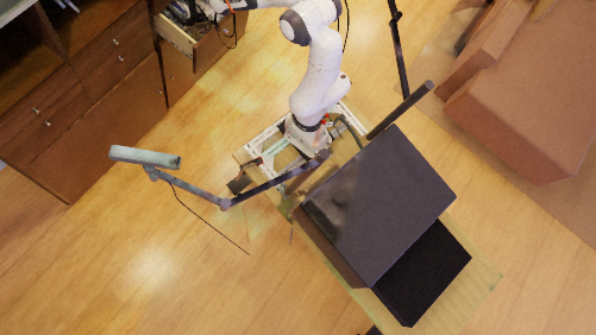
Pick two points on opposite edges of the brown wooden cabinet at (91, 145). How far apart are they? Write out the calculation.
Physical size ≈ 68.8 cm
Edges: (46, 187), (161, 83)
Apparent size = √((161 − 46)² + (187 − 83)²) = 155 px
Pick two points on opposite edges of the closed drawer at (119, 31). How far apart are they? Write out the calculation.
Physical size ≈ 34.5 cm
Edges: (73, 71), (147, 9)
Apparent size = √((147 − 73)² + (71 − 9)²) = 97 px
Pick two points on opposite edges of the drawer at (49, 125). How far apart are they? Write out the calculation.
Physical size ≈ 34.4 cm
Edges: (9, 161), (85, 93)
Apparent size = √((85 − 9)² + (161 − 93)²) = 102 px
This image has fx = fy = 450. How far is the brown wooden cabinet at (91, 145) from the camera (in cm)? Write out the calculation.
Depth = focal length × physical size ÷ apparent size = 450 × 68.8 ÷ 155 = 199.7 cm
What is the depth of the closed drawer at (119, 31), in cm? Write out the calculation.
Depth = focal length × physical size ÷ apparent size = 450 × 34.5 ÷ 97 = 160.1 cm
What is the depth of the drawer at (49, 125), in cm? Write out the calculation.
Depth = focal length × physical size ÷ apparent size = 450 × 34.4 ÷ 102 = 151.8 cm
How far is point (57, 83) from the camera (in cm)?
148.0
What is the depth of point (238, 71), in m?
2.794
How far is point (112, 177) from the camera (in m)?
2.429
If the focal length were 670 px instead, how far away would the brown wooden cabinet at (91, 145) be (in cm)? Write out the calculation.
Depth = focal length × physical size ÷ apparent size = 670 × 68.8 ÷ 155 = 297.4 cm
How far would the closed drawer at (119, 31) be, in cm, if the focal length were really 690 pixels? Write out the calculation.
Depth = focal length × physical size ÷ apparent size = 690 × 34.5 ÷ 97 = 245.4 cm
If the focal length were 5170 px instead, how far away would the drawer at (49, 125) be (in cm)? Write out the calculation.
Depth = focal length × physical size ÷ apparent size = 5170 × 34.4 ÷ 102 = 1743.6 cm
